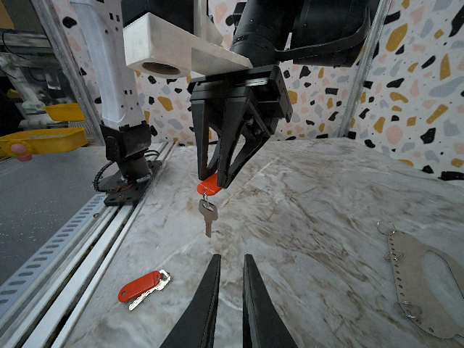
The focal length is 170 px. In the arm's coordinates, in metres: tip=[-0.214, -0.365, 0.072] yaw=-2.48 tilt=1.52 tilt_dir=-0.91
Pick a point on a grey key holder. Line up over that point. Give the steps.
Grey key holder: at (436, 315)
Spot straight below the gripper: (235, 343)
Error right in the picture ≈ 0.215 m
Error up in the picture ≈ 0.025 m
Picture right, in the arm's axes = (cos(yaw), sin(yaw)) = (cos(-2.48), sin(-2.48)) = (-0.789, -0.614)
Picture up, in the arm's axes = (-sin(yaw), cos(yaw)) = (0.614, -0.789)
Move = error right × picture right + error up × picture up = 0.215 × (-0.789, -0.614) + 0.025 × (0.614, -0.789) = (-0.154, -0.152) m
New position = tip + move = (-0.214, -0.365) + (-0.154, -0.152) = (-0.368, -0.517) m
Length of the move = √((-0.154)² + (-0.152)²) = 0.216 m
Already lined up (within 0.02 m)? 0.216 ≥ 0.02, so no
